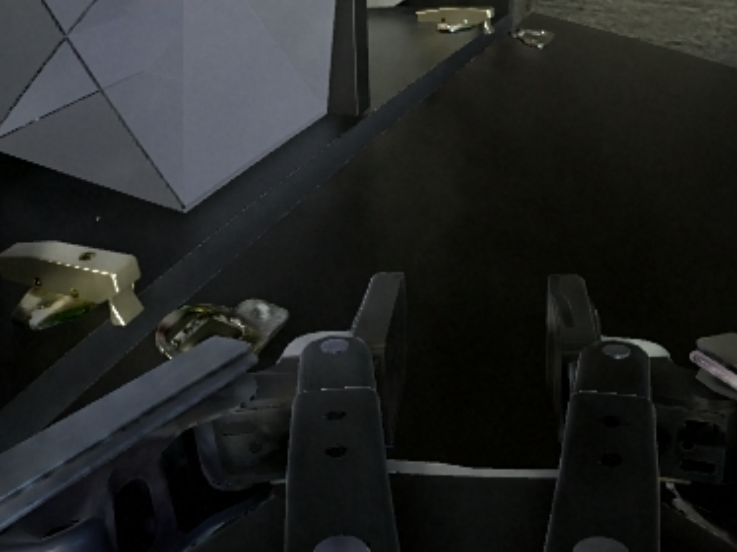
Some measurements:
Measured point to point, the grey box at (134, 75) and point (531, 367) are 24.3 cm apart.
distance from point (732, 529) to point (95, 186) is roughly 37.0 cm
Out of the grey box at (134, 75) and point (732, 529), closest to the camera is point (732, 529).
